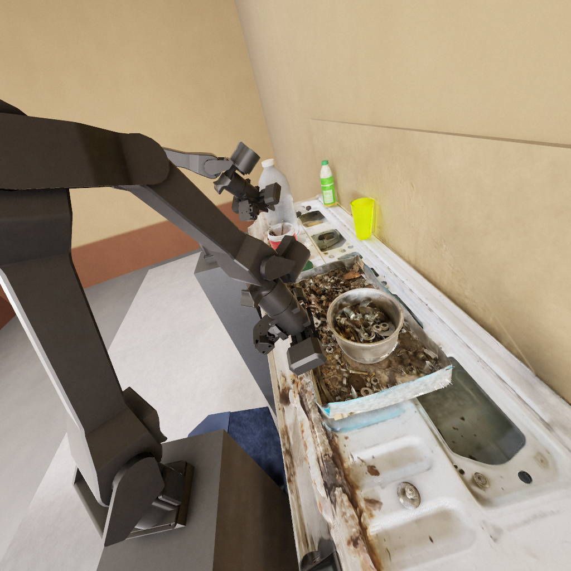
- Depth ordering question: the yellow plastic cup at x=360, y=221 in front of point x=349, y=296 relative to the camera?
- No.
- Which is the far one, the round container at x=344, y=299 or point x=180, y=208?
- The round container at x=344, y=299.
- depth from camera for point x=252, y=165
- About 26.0 inches.
